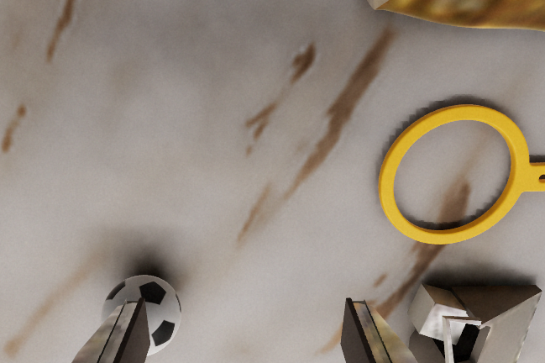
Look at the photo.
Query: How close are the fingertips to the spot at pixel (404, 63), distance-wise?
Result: 108 millimeters
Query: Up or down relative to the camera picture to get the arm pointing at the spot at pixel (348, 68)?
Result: Up
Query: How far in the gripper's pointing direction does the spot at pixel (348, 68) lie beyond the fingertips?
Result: 44 millimeters
